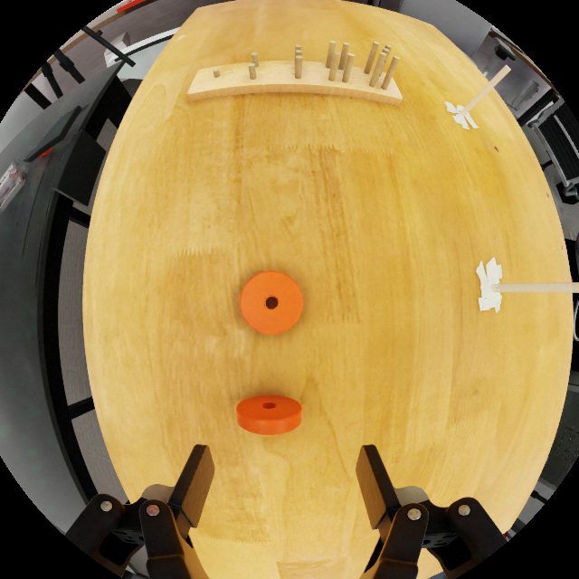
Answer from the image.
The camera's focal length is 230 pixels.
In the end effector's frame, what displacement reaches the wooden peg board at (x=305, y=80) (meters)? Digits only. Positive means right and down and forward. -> 0.017, -0.263, 0.093
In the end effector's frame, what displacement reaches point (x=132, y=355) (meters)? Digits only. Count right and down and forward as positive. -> -0.114, -0.025, 0.047
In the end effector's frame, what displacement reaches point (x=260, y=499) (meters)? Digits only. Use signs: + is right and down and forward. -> -0.021, 0.092, 0.021
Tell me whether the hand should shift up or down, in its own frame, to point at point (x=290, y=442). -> down
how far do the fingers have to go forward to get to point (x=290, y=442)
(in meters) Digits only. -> 0.036
